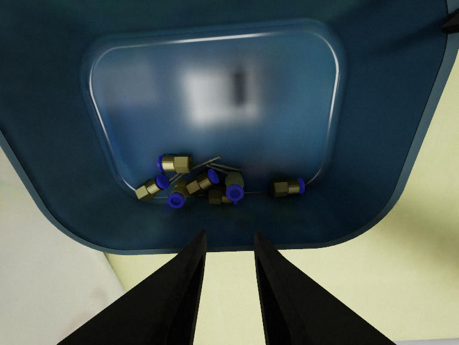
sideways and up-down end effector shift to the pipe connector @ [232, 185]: Right by 0.0 inches; up by 0.6 inches.
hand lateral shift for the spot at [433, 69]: Right by 3.9 inches.
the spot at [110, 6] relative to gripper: Left by 2.6 inches; up by 5.1 inches; forward by 1.4 inches.
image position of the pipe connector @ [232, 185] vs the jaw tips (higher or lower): Higher.
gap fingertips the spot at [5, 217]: 6.2 inches.
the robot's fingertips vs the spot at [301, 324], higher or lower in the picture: Higher.
